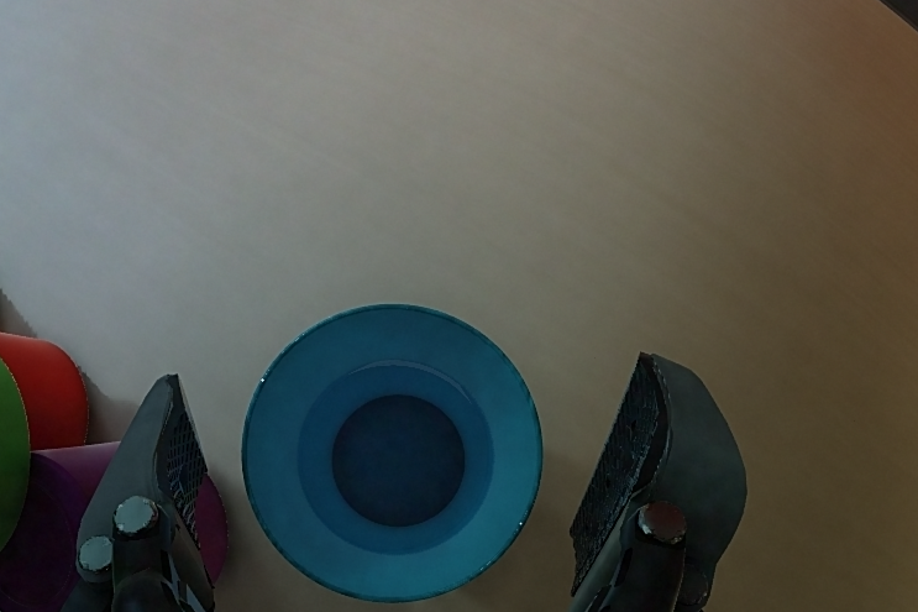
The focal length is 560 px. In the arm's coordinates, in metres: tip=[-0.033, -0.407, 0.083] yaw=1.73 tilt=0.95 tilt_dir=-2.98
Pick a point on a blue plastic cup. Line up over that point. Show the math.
Blue plastic cup: at (408, 470)
Going straight down, the gripper lands at: (404, 398)
Offset right in the picture ≈ 0.001 m
Offset up in the picture ≈ -0.023 m
Picture right, in the arm's axes = (cos(yaw), sin(yaw)) = (cos(1.73), sin(1.73)) = (-0.159, 0.987)
Picture up, in the arm's axes = (-sin(yaw), cos(yaw)) = (-0.987, -0.159)
Move = offset right × picture right + offset up × picture up = 0.001 × (-0.159, 0.987) + (-0.023) × (-0.987, -0.159) = (0.023, 0.005) m
Target = tip + move = (-0.033, -0.407) + (0.023, 0.005) = (-0.010, -0.402) m
Length of the move = √(0.023² + 0.005²) = 0.024 m
Already lined up (within 0.02 m)? 0.024 ≥ 0.02, so no
